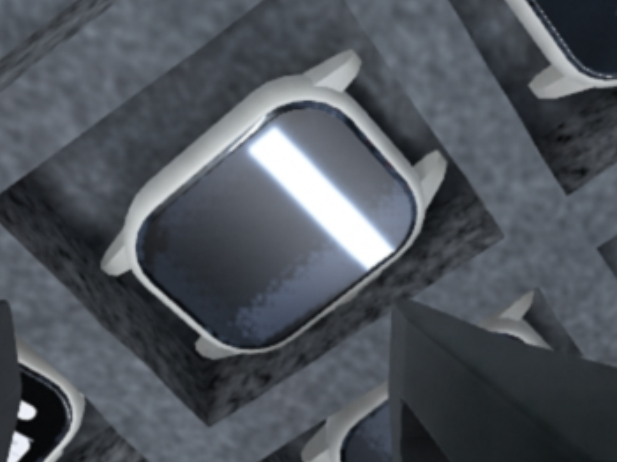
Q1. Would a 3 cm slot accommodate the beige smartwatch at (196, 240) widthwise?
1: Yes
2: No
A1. 2: No

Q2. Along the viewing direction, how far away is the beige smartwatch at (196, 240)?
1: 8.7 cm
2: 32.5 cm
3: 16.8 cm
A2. 3: 16.8 cm

